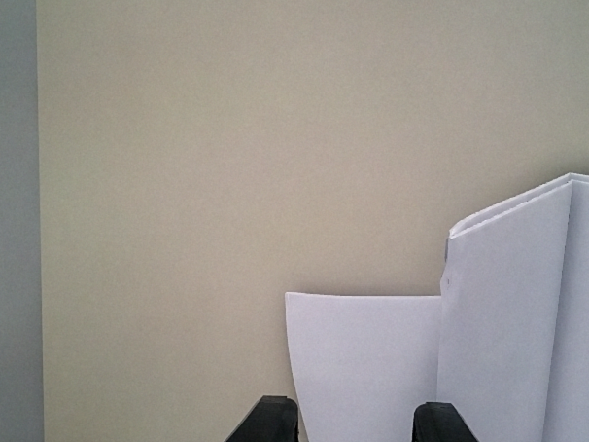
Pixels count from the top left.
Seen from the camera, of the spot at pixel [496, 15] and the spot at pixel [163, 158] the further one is the spot at pixel [163, 158].
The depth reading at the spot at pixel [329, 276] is 8 inches.
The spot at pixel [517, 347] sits 6 inches from the camera.
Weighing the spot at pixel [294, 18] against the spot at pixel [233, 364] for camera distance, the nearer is the spot at pixel [294, 18].
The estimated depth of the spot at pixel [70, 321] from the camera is 10 inches.
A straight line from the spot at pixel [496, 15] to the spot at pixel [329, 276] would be 3 inches long.
